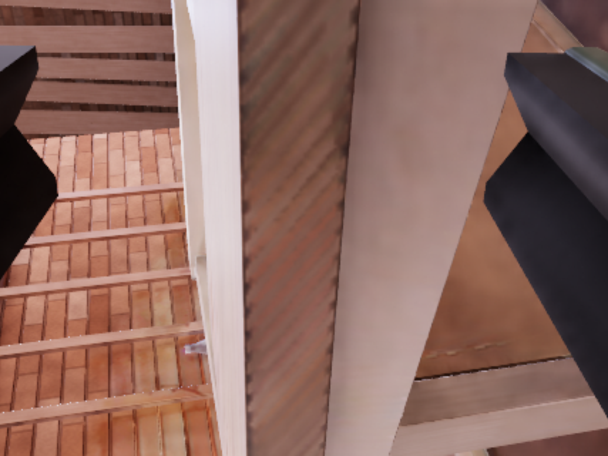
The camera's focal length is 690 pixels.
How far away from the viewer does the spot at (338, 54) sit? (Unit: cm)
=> 10.5 centimeters
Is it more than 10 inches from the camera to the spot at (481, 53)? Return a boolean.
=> false
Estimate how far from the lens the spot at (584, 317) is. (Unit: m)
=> 0.068 meters
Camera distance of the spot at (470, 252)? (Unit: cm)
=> 38.3 centimeters
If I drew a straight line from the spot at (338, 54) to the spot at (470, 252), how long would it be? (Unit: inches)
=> 11.6 inches
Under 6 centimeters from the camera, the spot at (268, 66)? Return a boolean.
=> false
